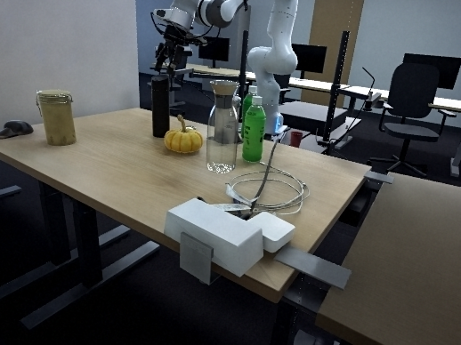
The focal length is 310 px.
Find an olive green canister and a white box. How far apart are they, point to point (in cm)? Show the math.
Olive green canister: at (58, 108), depth ≈ 98.5 cm
White box: at (209, 235), depth ≈ 54.1 cm
Offset across the image ≈ 60.1 cm
Depth offset = 98.5 - 54.1 = 44.4 cm
Straight-line distance = √(offset across the image² + depth offset²) = √(60.1² + 44.4²) = 74.7 cm
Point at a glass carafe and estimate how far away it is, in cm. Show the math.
Location: (227, 117)
Edge pixels: (221, 173), (223, 87)
Apparent size = √((223 - 221)² + (173 - 87)²) = 86 px
Physical size ≈ 24.1 cm
Depth = focal length × physical size / apparent size = 310 × 24.1 / 86 = 86.9 cm
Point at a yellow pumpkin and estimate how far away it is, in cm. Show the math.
Location: (173, 142)
Edge pixels: (172, 129), (195, 151)
Apparent size = √((195 - 172)² + (151 - 129)²) = 32 px
Physical size ≈ 10.7 cm
Depth = focal length × physical size / apparent size = 310 × 10.7 / 32 = 103.7 cm
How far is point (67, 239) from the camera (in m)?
1.624
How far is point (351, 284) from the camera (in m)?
0.529
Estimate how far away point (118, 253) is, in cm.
180.2
